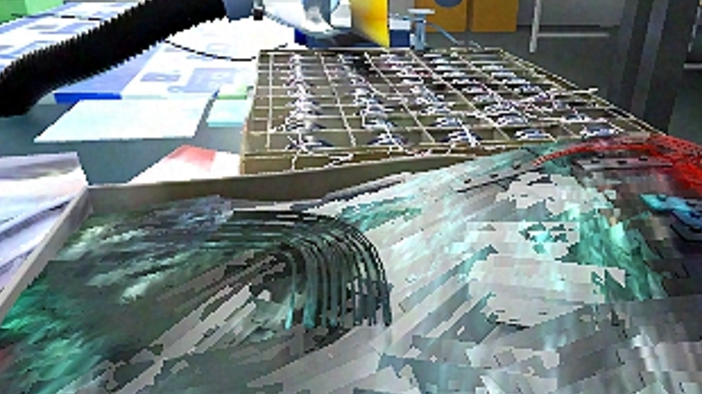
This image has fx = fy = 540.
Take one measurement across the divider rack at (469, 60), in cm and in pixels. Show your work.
Physical size: about 41.0 cm
Edge pixels: (247, 112), (599, 98)
Size in the image = sqrt((599 - 247)^2 + (112 - 98)^2) = 352 px
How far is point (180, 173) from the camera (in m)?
0.449
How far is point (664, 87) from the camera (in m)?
1.172
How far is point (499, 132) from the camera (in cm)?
51.9
